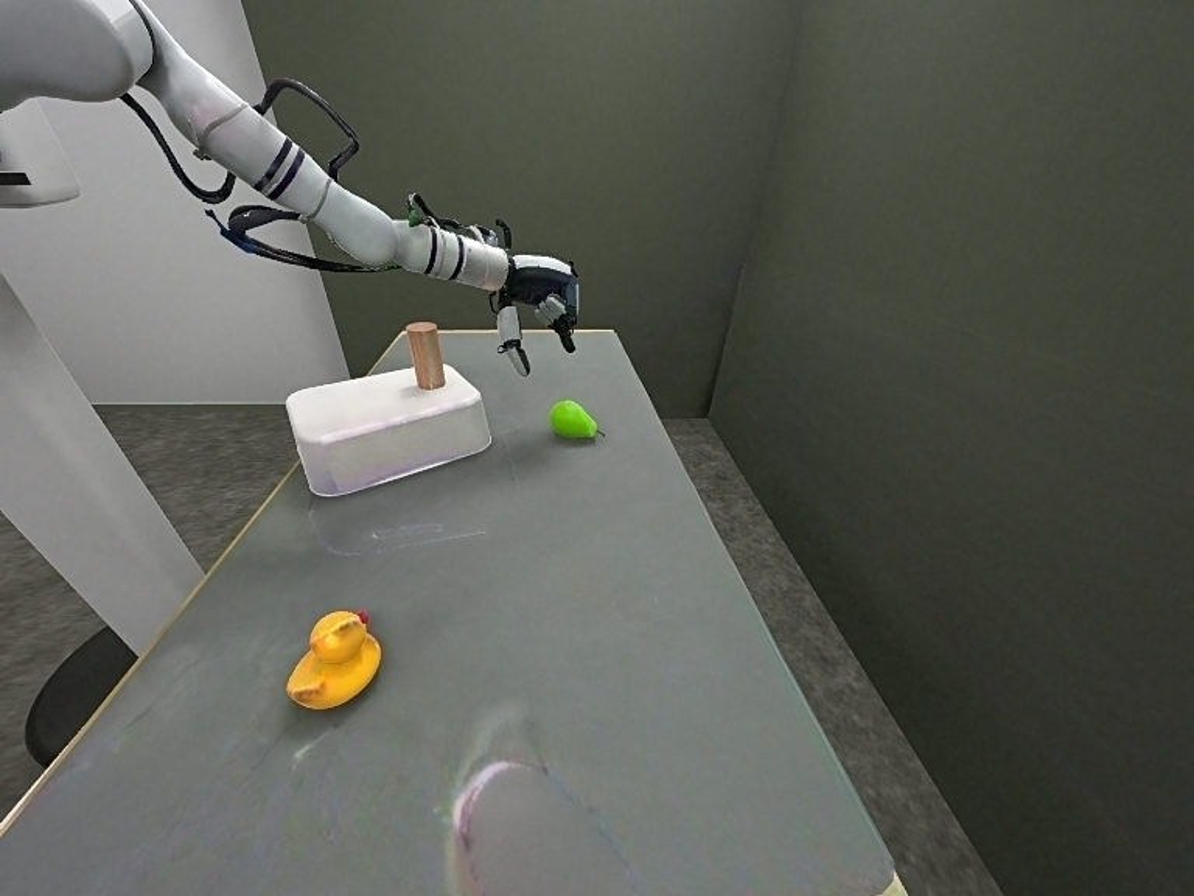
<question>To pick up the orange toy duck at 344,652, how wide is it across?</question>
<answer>5.9 centimeters</answer>
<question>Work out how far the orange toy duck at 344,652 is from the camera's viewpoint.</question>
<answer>36.3 centimeters</answer>
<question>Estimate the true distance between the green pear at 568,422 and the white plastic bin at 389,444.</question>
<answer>27.8 centimeters</answer>
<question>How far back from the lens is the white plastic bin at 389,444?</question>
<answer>62.2 centimeters</answer>
